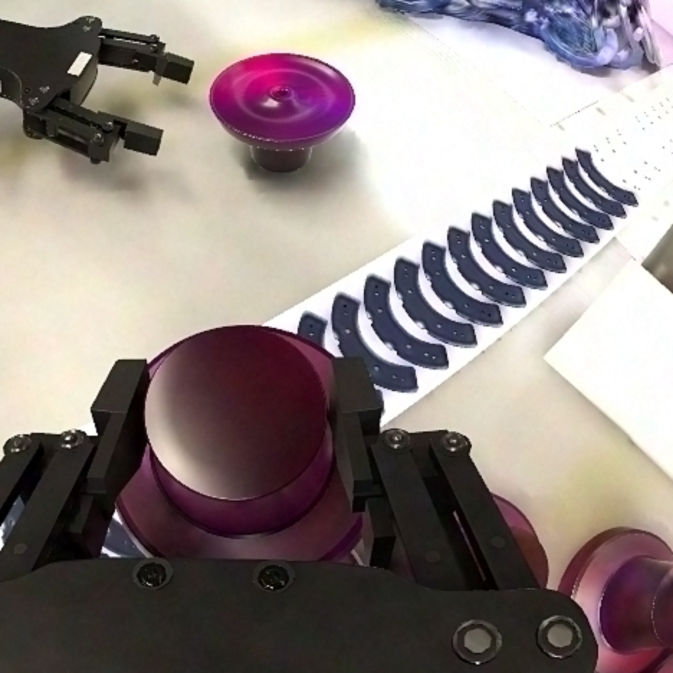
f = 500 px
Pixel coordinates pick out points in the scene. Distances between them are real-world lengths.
point-to-point distance the point at (420, 179)–the point at (97, 478) ... 10 inches
depth to the point at (558, 321) ... 10 inches
the point at (256, 248) ↔ the point at (361, 174) distance ... 3 inches
distant one of the point at (361, 174), the point at (245, 360) ... the point at (361, 174)
depth to the point at (256, 248) ... 10 inches
point-to-point distance the point at (558, 321)–the point at (245, 360) ... 8 inches
nearer the camera, the point at (97, 478) or the point at (420, 179) ... the point at (97, 478)
the point at (51, 82) observed depth ... 8 inches
